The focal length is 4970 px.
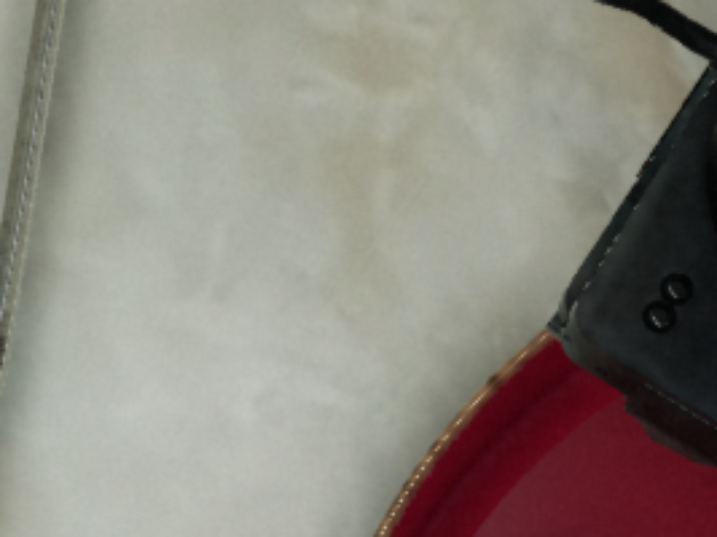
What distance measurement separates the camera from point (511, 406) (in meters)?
0.993

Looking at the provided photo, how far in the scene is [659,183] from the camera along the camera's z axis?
850 millimetres

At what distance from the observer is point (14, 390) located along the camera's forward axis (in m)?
0.984

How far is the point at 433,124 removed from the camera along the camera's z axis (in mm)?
1018

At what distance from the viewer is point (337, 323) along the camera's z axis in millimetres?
1003

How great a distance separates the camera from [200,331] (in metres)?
0.995

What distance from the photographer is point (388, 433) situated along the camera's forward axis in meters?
1.000

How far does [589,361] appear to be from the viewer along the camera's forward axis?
84.7cm
